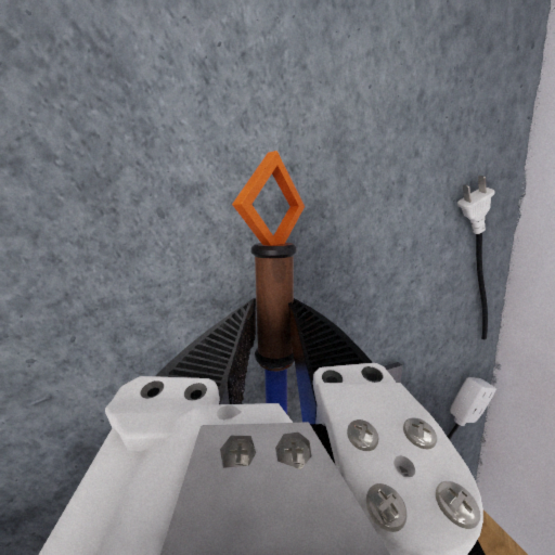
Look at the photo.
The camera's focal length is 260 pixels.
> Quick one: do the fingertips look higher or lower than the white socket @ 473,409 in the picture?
In the picture, the fingertips appear higher than the white socket @ 473,409.
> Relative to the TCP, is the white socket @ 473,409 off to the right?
Yes.
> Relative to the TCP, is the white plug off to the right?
Yes.
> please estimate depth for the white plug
0.215 m from the camera.
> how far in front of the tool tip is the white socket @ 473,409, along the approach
That'd be 0.085 m.
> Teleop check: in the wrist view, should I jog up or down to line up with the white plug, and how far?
Move 0.024 m up.
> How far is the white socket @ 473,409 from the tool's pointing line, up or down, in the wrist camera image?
Should be 0.187 m down.
